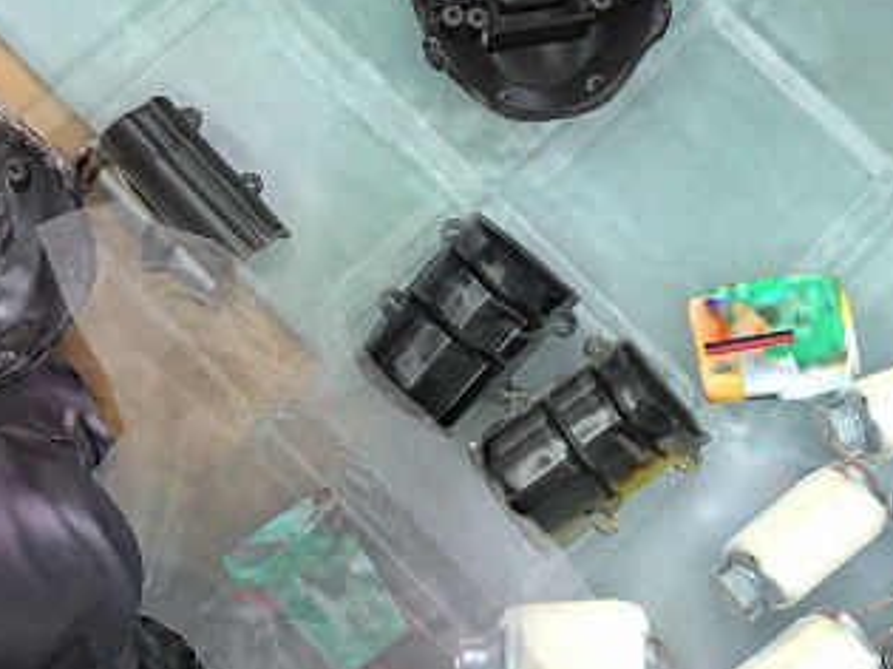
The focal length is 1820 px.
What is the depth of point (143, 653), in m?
0.300
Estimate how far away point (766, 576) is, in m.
0.331
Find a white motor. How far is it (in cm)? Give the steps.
Location: (809, 540)
Edges: (731, 613), (869, 467)
Span in the image = sqrt((869 - 731)^2 + (613 - 467)^2) = 201 px
Real span: about 3.7 cm
Distance from the camera = focal length * real span / span in the image = 1820 * 3.7 / 201 = 33.5 cm
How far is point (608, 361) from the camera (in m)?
0.349
